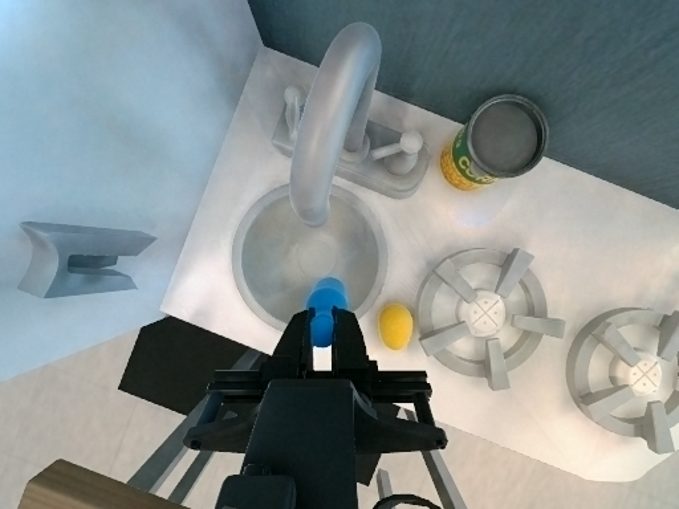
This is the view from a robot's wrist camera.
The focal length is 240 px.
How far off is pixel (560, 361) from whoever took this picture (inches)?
10.0 in
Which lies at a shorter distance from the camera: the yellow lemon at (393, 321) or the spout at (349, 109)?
The spout
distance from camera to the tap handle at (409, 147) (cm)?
19.1 cm
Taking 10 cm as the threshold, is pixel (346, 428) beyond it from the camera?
No
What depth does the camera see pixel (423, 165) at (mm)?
235 mm
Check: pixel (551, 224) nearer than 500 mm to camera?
Yes
